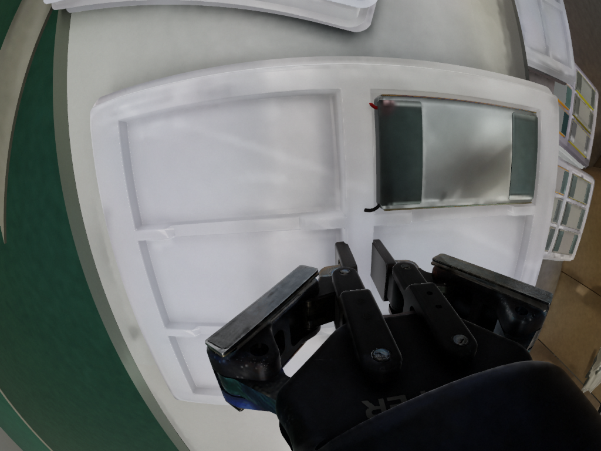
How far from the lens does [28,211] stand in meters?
0.184

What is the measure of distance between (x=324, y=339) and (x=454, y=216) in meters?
0.123

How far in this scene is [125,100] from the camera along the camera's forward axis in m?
0.131

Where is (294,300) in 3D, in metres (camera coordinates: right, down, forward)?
(-0.002, 0.029, 0.106)

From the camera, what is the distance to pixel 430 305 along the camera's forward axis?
8.7 centimetres

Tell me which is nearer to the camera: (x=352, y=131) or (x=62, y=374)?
(x=352, y=131)

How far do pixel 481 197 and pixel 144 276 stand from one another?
22.3 centimetres

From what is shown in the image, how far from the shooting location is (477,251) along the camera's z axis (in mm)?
172

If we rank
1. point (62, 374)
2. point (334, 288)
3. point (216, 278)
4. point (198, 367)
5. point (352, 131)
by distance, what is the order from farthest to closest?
point (62, 374)
point (198, 367)
point (216, 278)
point (352, 131)
point (334, 288)

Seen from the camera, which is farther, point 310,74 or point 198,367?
point 198,367

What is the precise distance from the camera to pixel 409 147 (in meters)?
0.139

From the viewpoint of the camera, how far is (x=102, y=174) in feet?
0.471

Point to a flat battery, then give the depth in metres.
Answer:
(451,169), 0.143 metres

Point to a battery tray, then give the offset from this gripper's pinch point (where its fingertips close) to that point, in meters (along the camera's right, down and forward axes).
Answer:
(577,155), offset (0.710, -0.205, 0.305)

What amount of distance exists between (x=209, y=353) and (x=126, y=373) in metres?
0.262

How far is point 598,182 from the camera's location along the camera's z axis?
78.3cm

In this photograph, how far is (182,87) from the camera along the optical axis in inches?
5.14

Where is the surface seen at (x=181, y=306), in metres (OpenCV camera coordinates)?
(-0.085, 0.058, 0.182)

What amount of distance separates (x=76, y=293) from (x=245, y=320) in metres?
0.238
